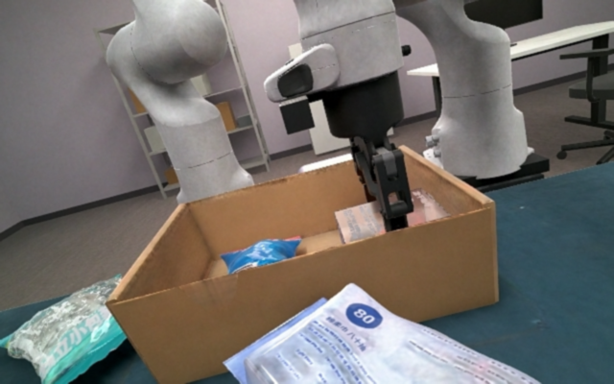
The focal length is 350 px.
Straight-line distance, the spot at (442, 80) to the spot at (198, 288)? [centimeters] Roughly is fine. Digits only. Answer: 52
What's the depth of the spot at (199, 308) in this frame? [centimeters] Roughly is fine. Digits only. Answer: 33
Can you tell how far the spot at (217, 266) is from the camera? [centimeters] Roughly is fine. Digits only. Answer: 57
